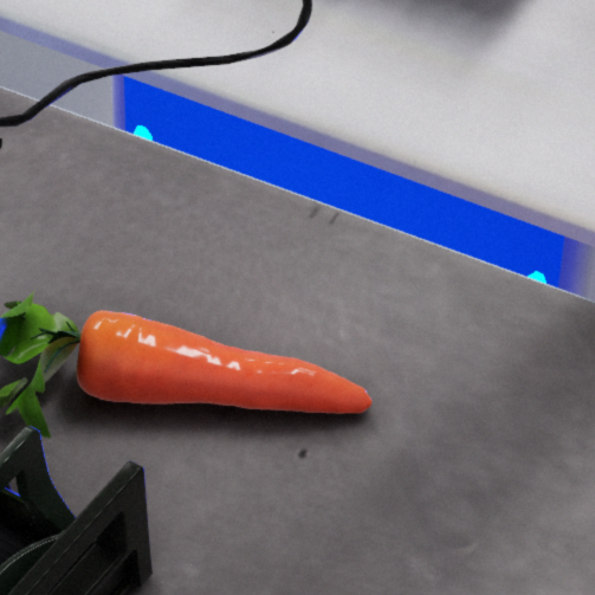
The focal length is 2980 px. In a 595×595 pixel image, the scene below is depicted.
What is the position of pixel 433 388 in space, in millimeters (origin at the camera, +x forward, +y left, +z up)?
(1398, -64, -43)

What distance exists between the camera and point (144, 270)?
4.748 feet

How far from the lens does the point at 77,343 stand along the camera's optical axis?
138.7 centimetres

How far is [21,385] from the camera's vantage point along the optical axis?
137.8 cm

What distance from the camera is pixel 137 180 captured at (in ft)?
4.887

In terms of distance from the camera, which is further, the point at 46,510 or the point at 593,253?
the point at 593,253

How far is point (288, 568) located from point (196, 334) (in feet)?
0.482

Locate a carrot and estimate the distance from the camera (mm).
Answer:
[120, 360], 1363 mm

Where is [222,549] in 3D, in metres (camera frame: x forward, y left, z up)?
(1.330, 0.033, -0.113)

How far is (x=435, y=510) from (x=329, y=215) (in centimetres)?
19.2

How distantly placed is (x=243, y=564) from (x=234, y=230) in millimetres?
208

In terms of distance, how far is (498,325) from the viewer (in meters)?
1.426

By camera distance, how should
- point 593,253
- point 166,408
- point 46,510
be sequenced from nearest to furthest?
1. point 46,510
2. point 166,408
3. point 593,253

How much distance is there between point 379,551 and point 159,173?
26.1 cm

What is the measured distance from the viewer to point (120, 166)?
1496 mm

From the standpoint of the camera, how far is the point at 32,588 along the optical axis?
1216 mm

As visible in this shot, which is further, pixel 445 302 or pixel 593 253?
pixel 593 253

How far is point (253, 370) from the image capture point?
4.490 feet
